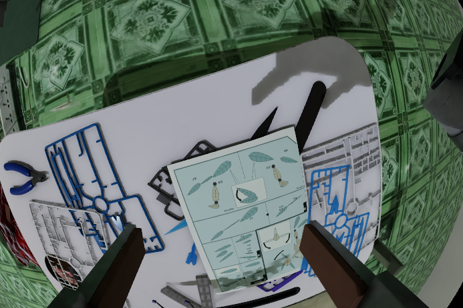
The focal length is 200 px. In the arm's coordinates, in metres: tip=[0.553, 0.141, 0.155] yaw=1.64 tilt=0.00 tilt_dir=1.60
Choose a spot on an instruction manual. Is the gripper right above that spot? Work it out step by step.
Instruction manual: at (250, 199)
Where the gripper would land: (213, 168)
Gap right in the image ~ 0.042 m
Gap up in the image ~ -0.036 m
Image right, in the arm's axes = (cos(yaw), sin(yaw)) = (cos(1.64), sin(1.64)) = (-0.069, 0.998)
Image up, in the arm's axes = (-sin(yaw), cos(yaw)) = (-0.998, -0.069)
Move = gap right * image right + gap up * image up = 0.042 * (-0.069, 0.998) + (-0.036) * (-0.998, -0.069) = (0.033, 0.044) m
Goal = tip + move = (0.553, 0.141) + (0.033, 0.044) = (0.586, 0.185) m
Length of the move = sqrt(0.033**2 + 0.044**2) = 0.055 m
Lined up (within 0.02 m)? 0.055 >= 0.02, so no
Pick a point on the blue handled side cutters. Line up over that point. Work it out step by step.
Blue handled side cutters: at (21, 169)
Where the gripper would land: (213, 168)
Gap right in the image ~ -0.287 m
Gap up in the image ~ -0.010 m
Image right, in the arm's axes = (cos(yaw), sin(yaw)) = (cos(1.64), sin(1.64)) = (-0.069, 0.998)
Image up, in the arm's axes = (-sin(yaw), cos(yaw)) = (-0.998, -0.069)
Move = gap right * image right + gap up * image up = -0.287 * (-0.069, 0.998) + (-0.010) * (-0.998, -0.069) = (0.030, -0.286) m
Goal = tip + move = (0.553, 0.141) + (0.030, -0.286) = (0.583, -0.145) m
Length of the move = sqrt(0.030**2 + (-0.286)**2) = 0.288 m
Lined up to begin with (within 0.02 m)? 0.288 >= 0.02, so no
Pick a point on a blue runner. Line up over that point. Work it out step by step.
Blue runner: at (80, 131)
Where the gripper would land: (213, 168)
Gap right in the image ~ -0.160 m
Gap up in the image ~ 0.043 m
Image right, in the arm's axes = (cos(yaw), sin(yaw)) = (cos(1.64), sin(1.64)) = (-0.069, 0.998)
Image up, in the arm's axes = (-sin(yaw), cos(yaw)) = (-0.998, -0.069)
Move = gap right * image right + gap up * image up = -0.160 * (-0.069, 0.998) + 0.043 * (-0.998, -0.069) = (-0.032, -0.163) m
Goal = tip + move = (0.553, 0.141) + (-0.032, -0.163) = (0.521, -0.022) m
Length of the move = sqrt((-0.032)**2 + (-0.163)**2) = 0.166 m
Lined up to begin with (within 0.02 m)? 0.166 >= 0.02, so no
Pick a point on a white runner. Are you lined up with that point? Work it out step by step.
White runner: at (339, 139)
Where the gripper would land: (213, 168)
Gap right in the image ~ 0.157 m
Gap up in the image ~ 0.032 m
Image right, in the arm's axes = (cos(yaw), sin(yaw)) = (cos(1.64), sin(1.64)) = (-0.069, 0.998)
Image up, in the arm's axes = (-sin(yaw), cos(yaw)) = (-0.998, -0.069)
Move = gap right * image right + gap up * image up = 0.157 * (-0.069, 0.998) + 0.032 * (-0.998, -0.069) = (-0.043, 0.154) m
Goal = tip + move = (0.553, 0.141) + (-0.043, 0.154) = (0.510, 0.295) m
Length of the move = sqrt((-0.043)**2 + 0.154**2) = 0.160 m
Lined up (within 0.02 m)? 0.160 >= 0.02, so no
